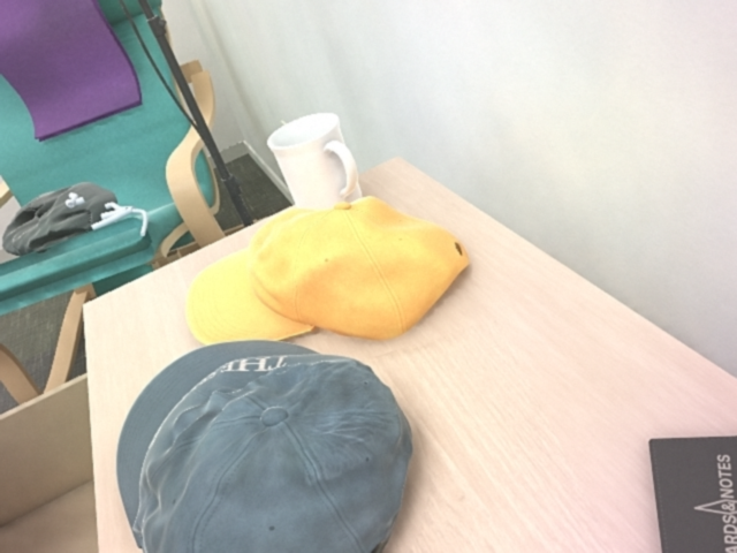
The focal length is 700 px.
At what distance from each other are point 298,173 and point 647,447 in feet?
1.425

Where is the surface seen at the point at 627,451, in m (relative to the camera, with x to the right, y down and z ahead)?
(0.150, 0.101, 0.404)

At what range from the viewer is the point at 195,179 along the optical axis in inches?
59.05

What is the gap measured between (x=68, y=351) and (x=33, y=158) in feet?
1.842

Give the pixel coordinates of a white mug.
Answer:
(323, 145)

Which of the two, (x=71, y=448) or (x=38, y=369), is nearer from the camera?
(x=71, y=448)

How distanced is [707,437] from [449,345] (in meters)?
0.194

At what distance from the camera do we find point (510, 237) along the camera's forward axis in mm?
623

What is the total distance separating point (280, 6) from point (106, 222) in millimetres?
532

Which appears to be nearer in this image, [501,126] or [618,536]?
[618,536]

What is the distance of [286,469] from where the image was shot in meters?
0.357

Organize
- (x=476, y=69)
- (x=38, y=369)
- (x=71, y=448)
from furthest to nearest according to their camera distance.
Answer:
(x=38, y=369) > (x=71, y=448) > (x=476, y=69)

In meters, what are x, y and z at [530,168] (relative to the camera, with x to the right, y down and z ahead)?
(0.163, -0.109, 0.705)

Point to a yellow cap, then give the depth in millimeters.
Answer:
(373,296), 537 millimeters

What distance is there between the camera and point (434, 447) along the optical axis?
1.477 feet

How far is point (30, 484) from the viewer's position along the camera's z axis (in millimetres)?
780

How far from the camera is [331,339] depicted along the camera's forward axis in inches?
22.85

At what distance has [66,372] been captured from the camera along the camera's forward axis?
6.463ft

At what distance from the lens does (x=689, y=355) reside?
17.65 inches
